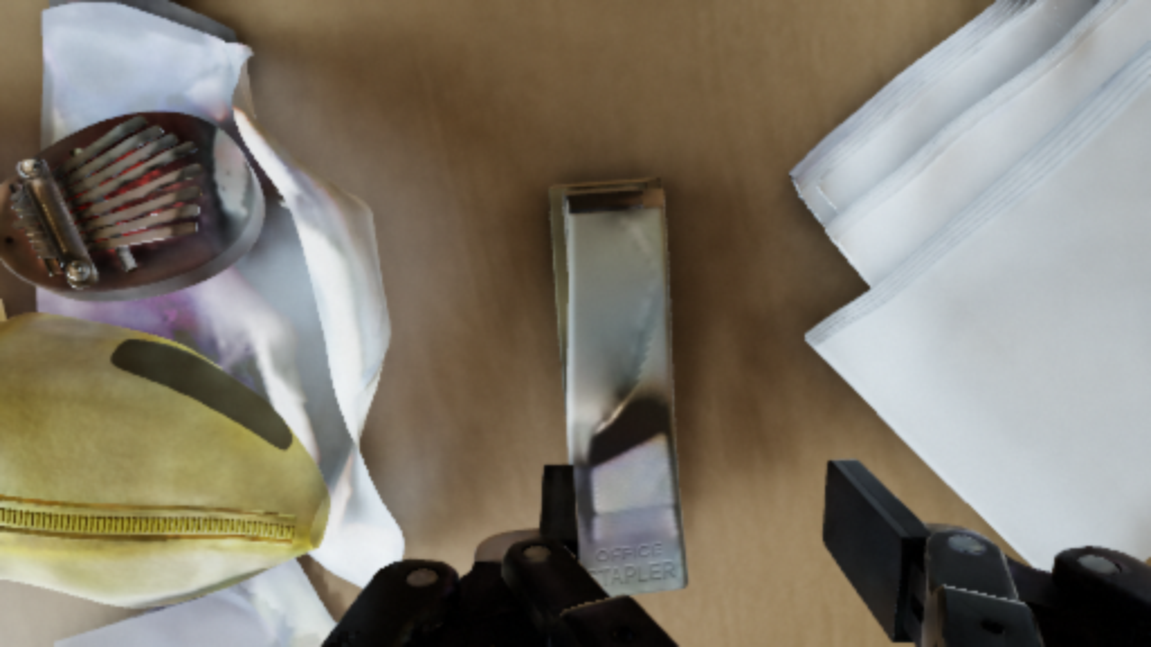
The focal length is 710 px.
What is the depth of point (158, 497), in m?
0.208
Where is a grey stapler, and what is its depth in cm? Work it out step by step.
Pixel: (637, 538)
Opposite edges: (605, 182), (634, 594)
Apparent size = √((634 - 605)² + (594 - 182)²) = 413 px
Actual size ≈ 12.8 cm
Distance from the camera = focal length × actual size / apparent size = 710 × 12.8 / 413 = 22.0 cm
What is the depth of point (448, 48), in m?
0.229
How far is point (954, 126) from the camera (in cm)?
21.3
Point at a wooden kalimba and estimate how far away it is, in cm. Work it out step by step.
Pixel: (97, 189)
Opposite edges: (110, 119), (146, 298)
Apparent size = √((146 - 110)² + (298 - 119)²) = 183 px
Actual size ≈ 5.4 cm
Distance from the camera = focal length × actual size / apparent size = 710 × 5.4 / 183 = 21.0 cm
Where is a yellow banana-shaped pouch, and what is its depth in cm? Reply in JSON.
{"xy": [169, 468], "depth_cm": 20.8}
